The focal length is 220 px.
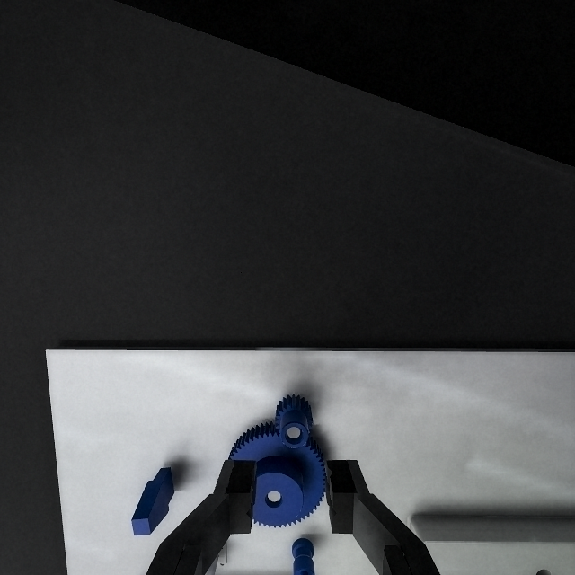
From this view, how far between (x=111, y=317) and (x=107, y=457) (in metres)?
0.09

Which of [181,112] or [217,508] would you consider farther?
[181,112]

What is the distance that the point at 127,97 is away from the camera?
12.7cm

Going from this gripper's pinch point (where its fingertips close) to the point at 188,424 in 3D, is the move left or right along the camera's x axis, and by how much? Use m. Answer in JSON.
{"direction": "left", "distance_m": 0.065}

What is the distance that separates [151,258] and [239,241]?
0.06m

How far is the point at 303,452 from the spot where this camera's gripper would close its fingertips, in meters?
0.03

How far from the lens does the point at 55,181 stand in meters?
0.13

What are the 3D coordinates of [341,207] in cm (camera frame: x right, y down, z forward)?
(3.3, -4.9, 13.2)

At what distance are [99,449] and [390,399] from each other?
0.19m

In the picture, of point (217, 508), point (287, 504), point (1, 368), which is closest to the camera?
point (217, 508)

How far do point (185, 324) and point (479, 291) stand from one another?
187 millimetres

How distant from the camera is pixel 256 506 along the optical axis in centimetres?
12.1

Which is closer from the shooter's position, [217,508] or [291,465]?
[217,508]

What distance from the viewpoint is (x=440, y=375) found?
0.14 m

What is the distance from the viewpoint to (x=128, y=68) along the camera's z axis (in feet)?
0.41

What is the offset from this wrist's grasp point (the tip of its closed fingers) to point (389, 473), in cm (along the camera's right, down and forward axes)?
(6.5, 3.2, 3.6)

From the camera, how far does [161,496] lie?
127mm

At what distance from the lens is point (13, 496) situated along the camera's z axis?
0.15 m

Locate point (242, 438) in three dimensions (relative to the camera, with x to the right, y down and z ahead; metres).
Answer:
(-0.028, 0.093, 0.133)

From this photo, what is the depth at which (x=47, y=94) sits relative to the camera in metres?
0.13

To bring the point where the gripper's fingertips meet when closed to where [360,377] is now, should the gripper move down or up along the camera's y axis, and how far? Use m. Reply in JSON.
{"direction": "up", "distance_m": 0.032}

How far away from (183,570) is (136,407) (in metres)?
0.10

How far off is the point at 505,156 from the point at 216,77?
0.18m

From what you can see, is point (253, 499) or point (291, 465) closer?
point (253, 499)

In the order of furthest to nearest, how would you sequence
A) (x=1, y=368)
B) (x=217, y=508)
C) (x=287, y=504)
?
(x=1, y=368)
(x=287, y=504)
(x=217, y=508)

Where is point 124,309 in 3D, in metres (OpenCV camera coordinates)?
(-0.104, 0.014, 0.138)

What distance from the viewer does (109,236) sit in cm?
13.4
